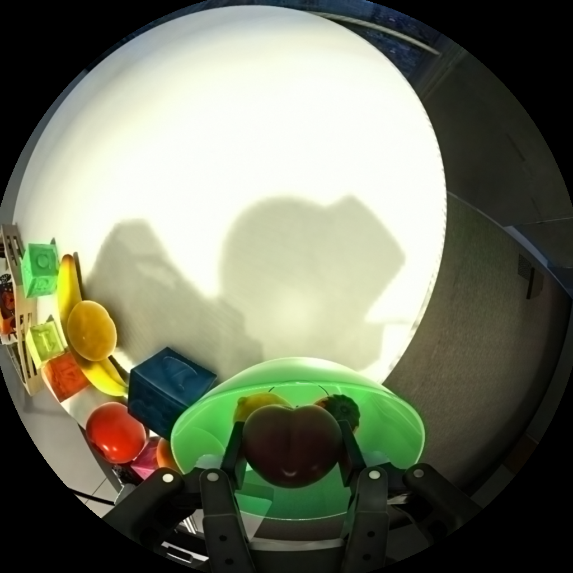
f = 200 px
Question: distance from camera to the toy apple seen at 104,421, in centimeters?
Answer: 12.2 centimeters.

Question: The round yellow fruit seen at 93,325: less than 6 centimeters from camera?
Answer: No.

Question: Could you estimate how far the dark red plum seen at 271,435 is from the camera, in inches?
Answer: 2.8 inches.

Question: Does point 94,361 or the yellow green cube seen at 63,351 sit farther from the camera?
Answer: The yellow green cube seen at 63,351.

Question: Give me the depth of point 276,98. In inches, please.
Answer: 5.4 inches.

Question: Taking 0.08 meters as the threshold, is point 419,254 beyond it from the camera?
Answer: Yes.

